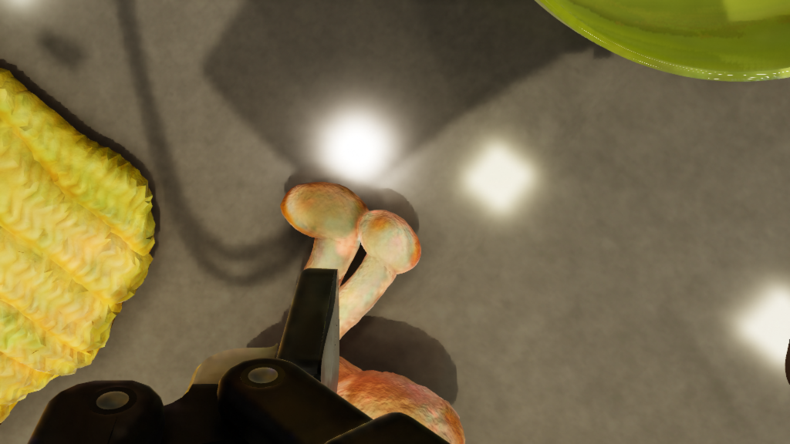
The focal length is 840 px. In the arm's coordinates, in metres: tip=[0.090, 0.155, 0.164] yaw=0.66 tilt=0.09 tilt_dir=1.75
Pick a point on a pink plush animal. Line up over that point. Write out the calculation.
Pink plush animal: pixel (332, 217)
Where the gripper would land: (455, 131)
Offset right in the image ≈ -0.050 m
Offset up in the image ≈ -0.031 m
Image right, in the arm's axes = (cos(yaw), sin(yaw)) = (cos(0.66), sin(0.66)) = (0.790, 0.613)
Image up, in the arm's axes = (-sin(yaw), cos(yaw)) = (-0.613, 0.790)
Move = offset right × image right + offset up × image up = -0.050 × (0.790, 0.613) + (-0.031) × (-0.613, 0.790) = (-0.020, -0.055) m
Goal = tip + move = (0.090, 0.155) + (-0.020, -0.055) = (0.070, 0.100) m
Length of the move = √((-0.020)² + (-0.055)²) = 0.059 m
Lined up before the move (within 0.02 m)? 0.059 ≥ 0.02, so no
